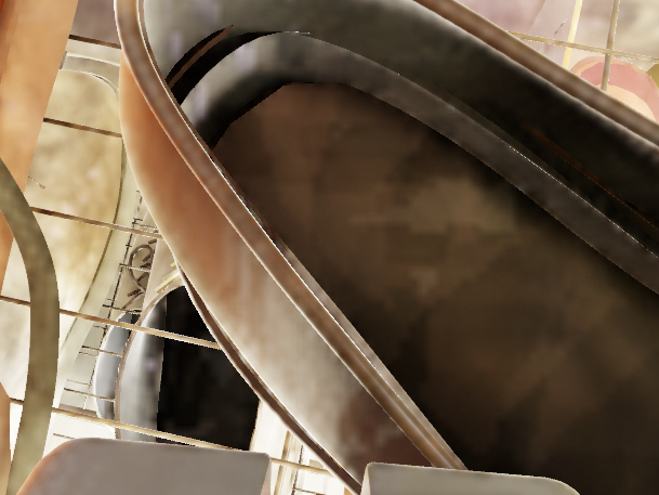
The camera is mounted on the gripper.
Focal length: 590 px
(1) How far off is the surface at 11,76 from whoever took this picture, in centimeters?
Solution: approx. 14.3 centimeters
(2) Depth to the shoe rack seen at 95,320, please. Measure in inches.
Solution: approx. 6.8 inches
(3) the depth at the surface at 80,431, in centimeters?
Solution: approx. 67.5 centimeters
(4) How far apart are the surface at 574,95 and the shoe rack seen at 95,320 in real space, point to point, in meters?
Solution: approx. 0.139 meters
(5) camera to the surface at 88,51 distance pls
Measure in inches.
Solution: approx. 16.0 inches
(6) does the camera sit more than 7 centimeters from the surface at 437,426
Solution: yes
